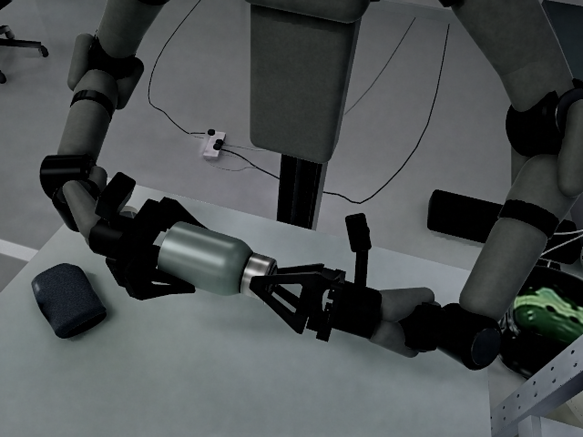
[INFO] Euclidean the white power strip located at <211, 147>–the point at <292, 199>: 1233 millimeters
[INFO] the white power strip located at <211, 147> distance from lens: 2196 millimeters
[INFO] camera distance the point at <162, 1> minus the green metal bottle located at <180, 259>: 131 millimeters
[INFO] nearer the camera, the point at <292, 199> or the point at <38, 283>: the point at <38, 283>
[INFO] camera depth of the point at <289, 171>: 1020 millimeters
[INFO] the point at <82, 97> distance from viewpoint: 671 millimeters
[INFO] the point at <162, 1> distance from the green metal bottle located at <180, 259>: 392 millimeters
